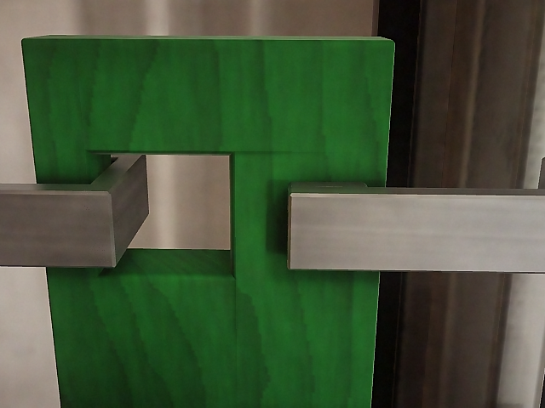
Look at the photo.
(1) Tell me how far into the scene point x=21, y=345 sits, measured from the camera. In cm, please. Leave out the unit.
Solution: 60.7
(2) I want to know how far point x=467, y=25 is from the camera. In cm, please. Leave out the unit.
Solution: 17.3
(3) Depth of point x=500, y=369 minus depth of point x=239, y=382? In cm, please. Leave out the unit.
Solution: 8.2
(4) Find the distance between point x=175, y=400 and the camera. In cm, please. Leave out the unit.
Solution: 7.2
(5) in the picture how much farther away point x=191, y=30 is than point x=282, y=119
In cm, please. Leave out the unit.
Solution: 45.8
